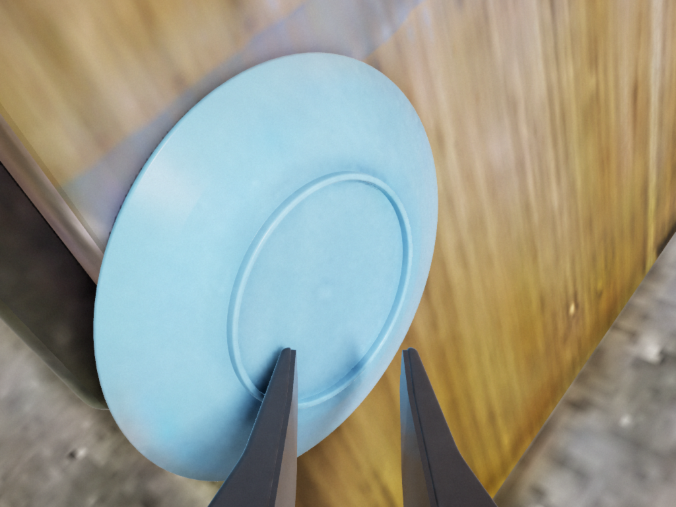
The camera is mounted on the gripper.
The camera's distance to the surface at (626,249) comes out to 12.3 in.
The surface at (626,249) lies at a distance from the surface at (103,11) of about 10.6 in.
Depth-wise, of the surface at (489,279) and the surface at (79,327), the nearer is the surface at (79,327).
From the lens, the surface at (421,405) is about 5.0 in away.
